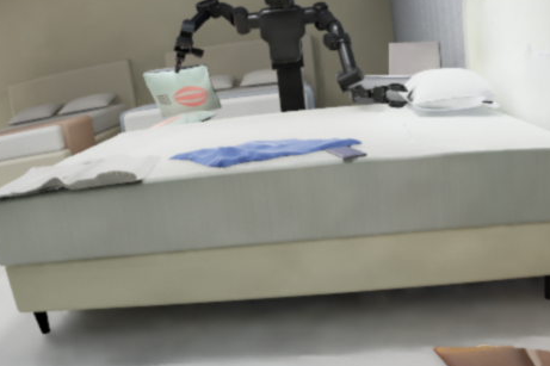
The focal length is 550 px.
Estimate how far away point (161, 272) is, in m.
1.72
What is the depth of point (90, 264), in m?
1.72
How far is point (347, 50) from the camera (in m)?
2.60
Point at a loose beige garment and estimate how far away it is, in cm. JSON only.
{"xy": [130, 173], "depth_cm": 156.6}
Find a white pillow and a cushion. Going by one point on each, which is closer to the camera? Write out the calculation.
White pillow: at (459, 85), depth ≈ 219.1 cm
Cushion: at (186, 86), depth ≈ 323.1 cm
Depths: 219.1 < 323.1
Answer: white pillow
